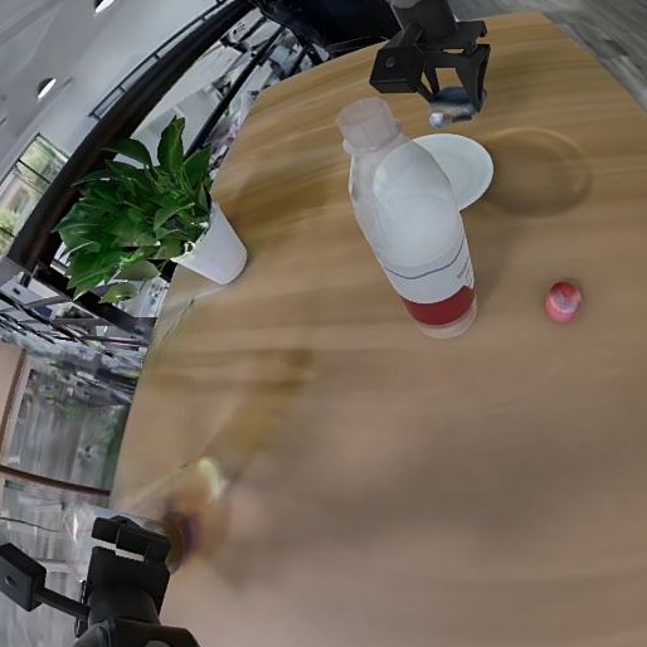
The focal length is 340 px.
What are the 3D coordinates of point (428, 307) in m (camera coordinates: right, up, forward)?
(0.077, 0.011, 0.243)

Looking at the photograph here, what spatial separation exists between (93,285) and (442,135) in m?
0.498

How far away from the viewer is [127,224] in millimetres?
300

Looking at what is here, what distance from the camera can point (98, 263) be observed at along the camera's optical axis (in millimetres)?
312

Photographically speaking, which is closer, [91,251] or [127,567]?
[127,567]

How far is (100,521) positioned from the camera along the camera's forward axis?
0.669 feet

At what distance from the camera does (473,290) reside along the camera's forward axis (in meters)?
0.254

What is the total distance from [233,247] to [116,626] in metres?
0.425

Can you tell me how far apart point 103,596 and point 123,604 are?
2.1 centimetres

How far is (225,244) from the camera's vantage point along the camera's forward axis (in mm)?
423

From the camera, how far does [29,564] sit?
13.8cm

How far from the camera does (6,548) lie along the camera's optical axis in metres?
0.135

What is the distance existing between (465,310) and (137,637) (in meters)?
0.307

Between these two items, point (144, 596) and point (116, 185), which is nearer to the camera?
point (144, 596)

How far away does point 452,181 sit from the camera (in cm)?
36.4

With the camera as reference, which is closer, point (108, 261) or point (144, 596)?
point (144, 596)

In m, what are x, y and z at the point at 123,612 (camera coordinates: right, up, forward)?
(-0.131, -0.200, 0.145)
